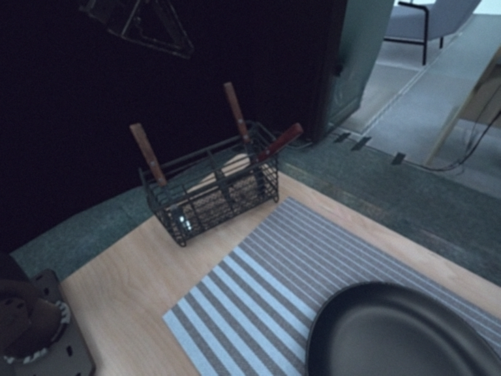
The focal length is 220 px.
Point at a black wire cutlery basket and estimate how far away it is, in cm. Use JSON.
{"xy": [192, 193], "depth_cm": 30.7}
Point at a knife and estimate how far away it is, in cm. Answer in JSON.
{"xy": [289, 135], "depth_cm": 30.4}
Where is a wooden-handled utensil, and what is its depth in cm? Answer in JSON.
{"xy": [141, 140], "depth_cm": 32.4}
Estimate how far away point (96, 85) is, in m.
1.021
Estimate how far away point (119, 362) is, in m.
0.287
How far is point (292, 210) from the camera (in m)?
0.426
